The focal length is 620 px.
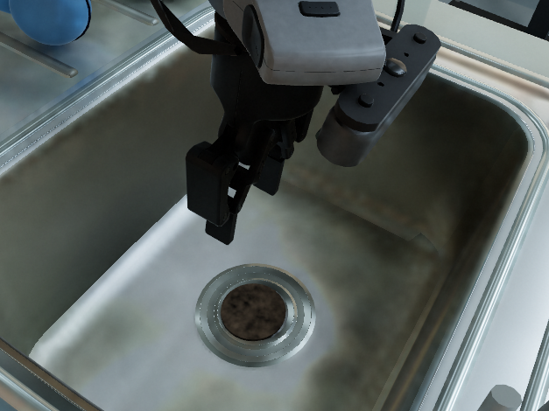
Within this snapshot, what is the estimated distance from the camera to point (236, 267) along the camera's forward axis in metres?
0.574

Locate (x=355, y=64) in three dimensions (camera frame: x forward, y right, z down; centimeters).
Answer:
(30.8, 4.1, -7.0)

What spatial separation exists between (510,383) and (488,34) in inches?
14.78

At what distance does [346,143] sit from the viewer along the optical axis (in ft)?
1.070

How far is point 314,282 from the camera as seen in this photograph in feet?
1.882

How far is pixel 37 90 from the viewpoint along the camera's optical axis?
17.98 inches

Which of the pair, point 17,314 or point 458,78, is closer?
point 17,314

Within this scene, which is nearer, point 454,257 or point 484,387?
point 484,387

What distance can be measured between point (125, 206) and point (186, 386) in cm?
16.1

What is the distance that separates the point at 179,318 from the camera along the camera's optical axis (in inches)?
20.89

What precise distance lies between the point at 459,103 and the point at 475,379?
0.269m

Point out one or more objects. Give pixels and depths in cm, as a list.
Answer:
- sink strainer (249, 323): 53.1 cm
- blue utensil (48, 13): 46.1 cm

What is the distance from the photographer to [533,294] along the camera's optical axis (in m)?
0.369

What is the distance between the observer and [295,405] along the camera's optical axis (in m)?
0.486

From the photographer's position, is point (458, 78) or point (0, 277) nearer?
point (0, 277)

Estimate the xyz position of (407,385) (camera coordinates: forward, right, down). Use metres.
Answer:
(0.359, 0.078, 0.106)

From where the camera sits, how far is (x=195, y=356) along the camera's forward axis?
50.8 centimetres

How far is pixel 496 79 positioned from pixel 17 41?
39.5cm
